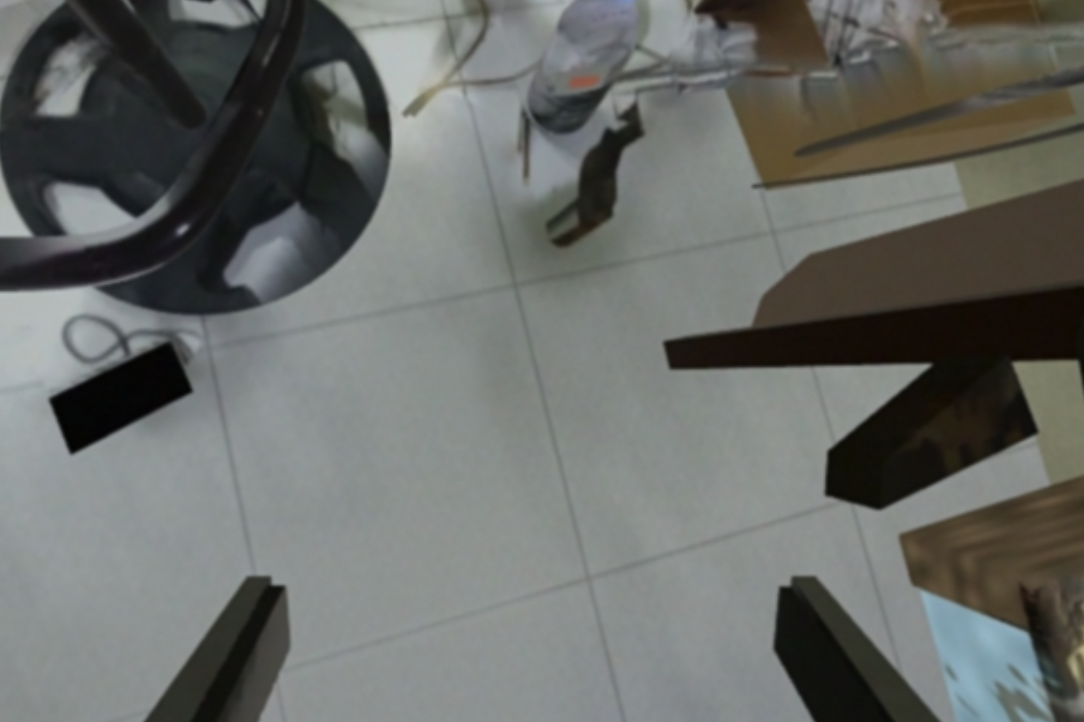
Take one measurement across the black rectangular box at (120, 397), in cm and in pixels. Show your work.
True span: about 6.9 cm
Endpoints: (107, 369), (132, 422)
Span in the image = sqrt((132 - 107)^2 + (422 - 369)^2) = 59 px
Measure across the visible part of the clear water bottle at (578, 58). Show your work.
True span: about 8.7 cm
Endpoints: (550, 40), (614, 82)
Span in the image = sqrt((614 - 550)^2 + (82 - 40)^2) = 77 px
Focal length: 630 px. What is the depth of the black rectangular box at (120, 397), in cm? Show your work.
Distance from the camera = focal length * true span / span in the image = 630 * 6.9 / 59 = 73.7 cm
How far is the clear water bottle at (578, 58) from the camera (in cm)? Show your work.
Distance from the camera = focal length * true span / span in the image = 630 * 8.7 / 77 = 71.2 cm
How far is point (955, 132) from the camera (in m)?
0.77
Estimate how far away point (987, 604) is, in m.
0.24
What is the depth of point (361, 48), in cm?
83.6
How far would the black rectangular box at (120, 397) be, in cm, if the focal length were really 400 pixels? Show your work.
Distance from the camera = focal length * true span / span in the image = 400 * 6.9 / 59 = 46.8 cm
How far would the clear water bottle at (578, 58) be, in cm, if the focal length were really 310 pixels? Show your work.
Distance from the camera = focal length * true span / span in the image = 310 * 8.7 / 77 = 35.0 cm
